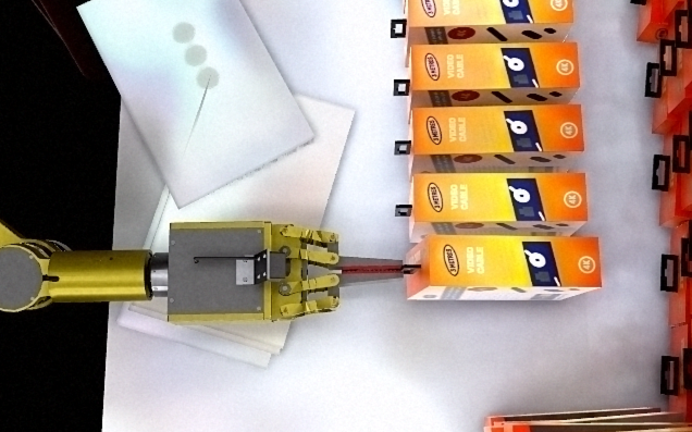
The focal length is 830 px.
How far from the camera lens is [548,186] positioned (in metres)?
0.759

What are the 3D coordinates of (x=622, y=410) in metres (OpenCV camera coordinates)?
(0.257, 0.181, 0.762)

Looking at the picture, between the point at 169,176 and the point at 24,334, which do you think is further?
the point at 24,334

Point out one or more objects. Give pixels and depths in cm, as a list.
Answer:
- orange box (534, 266): 73.5 cm
- white rectangular panel (230, 116): 88.0 cm

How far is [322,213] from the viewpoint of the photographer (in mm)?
855

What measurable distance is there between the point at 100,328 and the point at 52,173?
1.071 feet

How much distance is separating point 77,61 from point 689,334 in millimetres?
1277

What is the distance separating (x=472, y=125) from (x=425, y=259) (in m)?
0.138

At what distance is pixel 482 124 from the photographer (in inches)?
30.49

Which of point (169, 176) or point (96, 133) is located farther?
point (96, 133)

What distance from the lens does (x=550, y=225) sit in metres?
0.771

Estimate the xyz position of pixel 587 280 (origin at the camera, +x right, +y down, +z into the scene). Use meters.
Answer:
(0.216, 0.057, 0.738)

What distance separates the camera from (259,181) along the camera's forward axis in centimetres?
86.6

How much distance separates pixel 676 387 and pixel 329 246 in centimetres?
35.9

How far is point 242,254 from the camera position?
0.761 m

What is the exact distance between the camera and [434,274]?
0.721m

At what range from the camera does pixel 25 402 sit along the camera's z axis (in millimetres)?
1559

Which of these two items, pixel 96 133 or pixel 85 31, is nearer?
pixel 85 31
